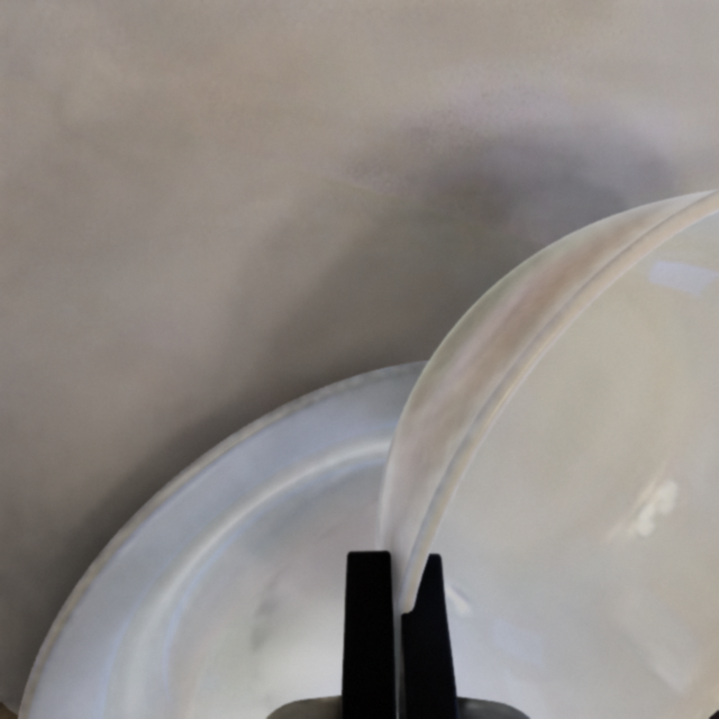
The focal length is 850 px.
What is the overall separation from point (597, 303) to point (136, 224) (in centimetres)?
9.9

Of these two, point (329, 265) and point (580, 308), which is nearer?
point (580, 308)

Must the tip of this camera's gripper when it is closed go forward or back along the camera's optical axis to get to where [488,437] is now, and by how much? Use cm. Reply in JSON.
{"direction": "forward", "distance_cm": 4.3}

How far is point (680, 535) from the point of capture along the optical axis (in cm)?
21.7

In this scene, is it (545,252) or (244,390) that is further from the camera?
(244,390)

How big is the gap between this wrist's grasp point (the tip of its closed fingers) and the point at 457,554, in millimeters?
55

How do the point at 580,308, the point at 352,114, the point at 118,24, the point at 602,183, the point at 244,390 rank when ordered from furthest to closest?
the point at 602,183, the point at 244,390, the point at 352,114, the point at 118,24, the point at 580,308

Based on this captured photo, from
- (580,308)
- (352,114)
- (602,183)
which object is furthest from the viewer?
(602,183)

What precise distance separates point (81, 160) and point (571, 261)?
8.6 cm

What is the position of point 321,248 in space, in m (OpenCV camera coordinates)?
(-0.008, -0.024, 0.181)

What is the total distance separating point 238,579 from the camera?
0.211 metres

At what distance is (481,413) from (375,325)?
0.082m

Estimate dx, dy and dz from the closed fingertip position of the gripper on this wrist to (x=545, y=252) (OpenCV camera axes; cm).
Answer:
(2.7, -5.8, 0.5)

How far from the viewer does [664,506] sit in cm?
21.8

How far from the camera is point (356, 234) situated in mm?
184

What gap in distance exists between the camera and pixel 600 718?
0.644 feet

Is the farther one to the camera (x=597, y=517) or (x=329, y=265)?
(x=597, y=517)

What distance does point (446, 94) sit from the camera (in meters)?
0.176

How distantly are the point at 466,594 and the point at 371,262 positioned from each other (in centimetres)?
8.0

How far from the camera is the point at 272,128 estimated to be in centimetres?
16.2

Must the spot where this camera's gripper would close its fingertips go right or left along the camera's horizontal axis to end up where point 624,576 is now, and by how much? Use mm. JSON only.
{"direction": "right", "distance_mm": 62}

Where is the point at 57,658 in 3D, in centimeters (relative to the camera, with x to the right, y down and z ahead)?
(-6.1, 6.1, 17.3)

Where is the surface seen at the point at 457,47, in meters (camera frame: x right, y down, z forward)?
(0.020, -0.064, 0.174)

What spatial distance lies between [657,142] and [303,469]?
0.388 ft

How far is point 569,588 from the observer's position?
213mm

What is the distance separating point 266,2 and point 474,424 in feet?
0.283

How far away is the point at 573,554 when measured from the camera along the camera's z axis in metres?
0.215
